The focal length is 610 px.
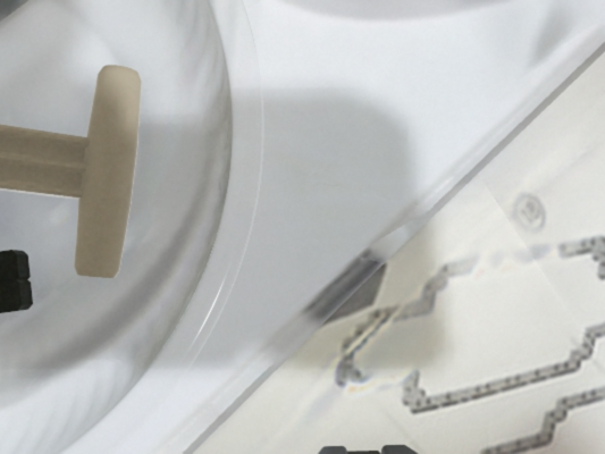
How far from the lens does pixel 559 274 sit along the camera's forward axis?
16.1cm

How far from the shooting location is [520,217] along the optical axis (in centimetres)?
16.2

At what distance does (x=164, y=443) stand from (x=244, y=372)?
0.093 feet

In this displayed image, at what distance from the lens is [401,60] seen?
16.8cm

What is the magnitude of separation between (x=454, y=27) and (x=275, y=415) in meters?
0.116

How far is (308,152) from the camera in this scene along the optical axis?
166mm

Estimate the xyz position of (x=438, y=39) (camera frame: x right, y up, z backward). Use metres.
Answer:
(0.038, 0.052, -0.169)

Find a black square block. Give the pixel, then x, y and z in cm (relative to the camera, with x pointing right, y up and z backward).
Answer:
(1, 285), at (-7.7, -1.5, -15.4)

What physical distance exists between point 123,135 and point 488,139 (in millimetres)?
97

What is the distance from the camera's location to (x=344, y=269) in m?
0.164

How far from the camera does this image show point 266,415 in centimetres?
15.8

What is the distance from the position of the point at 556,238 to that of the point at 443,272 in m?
0.031

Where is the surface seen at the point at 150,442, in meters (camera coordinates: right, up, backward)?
(-0.041, -0.057, -0.161)

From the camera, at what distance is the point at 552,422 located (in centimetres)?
15.8

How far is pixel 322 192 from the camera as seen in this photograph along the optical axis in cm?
16.6
